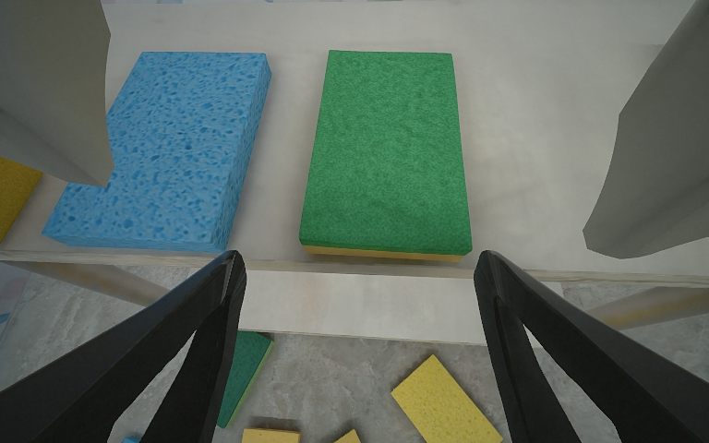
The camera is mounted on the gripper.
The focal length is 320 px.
Along the gripper's pointing direction, how far is the fingertip plane from the blue sponge at 194,158, in mm?

62 mm.

whats the distance to the green cleaning sponge at 383,199 from the gripper fingers
In mm, please.

35 mm.

At what distance from the camera does the spot at 125,197 appear, in mm?

142 mm.

pointing line of jaws within 8 mm of the spot at 400,189
Write 1 for yes and 0 for no.

0

Left or right of the claw is the blue sponge at 194,158?

Left.

Compute the distance from the fingertips to the spot at 412,288. In mm, please.

326 mm.

How much left-right adjustment before the fingers are lined up with the spot at 125,197, in mm?

Left 105 mm.

